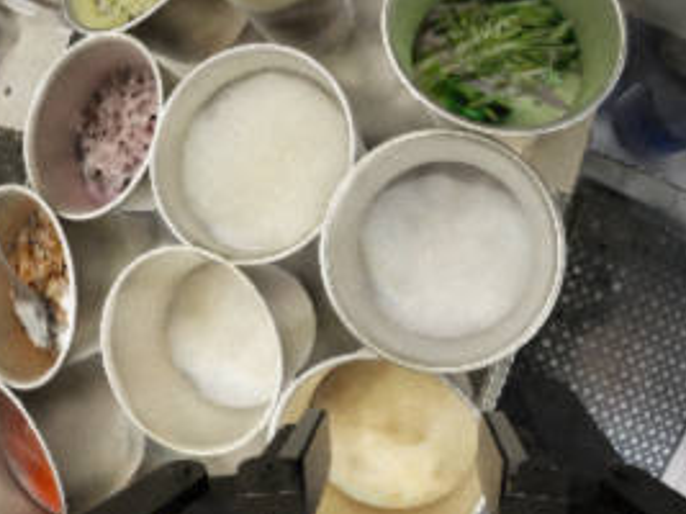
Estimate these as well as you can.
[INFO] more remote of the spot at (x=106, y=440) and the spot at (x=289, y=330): The spot at (x=106, y=440)
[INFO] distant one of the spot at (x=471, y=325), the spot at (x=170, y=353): The spot at (x=170, y=353)
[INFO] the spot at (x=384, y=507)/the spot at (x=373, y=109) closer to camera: The spot at (x=384, y=507)
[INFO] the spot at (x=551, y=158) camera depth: 33.0 cm
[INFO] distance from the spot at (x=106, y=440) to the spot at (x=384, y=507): 22.8 cm
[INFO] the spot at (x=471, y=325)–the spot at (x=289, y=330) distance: 10.6 cm
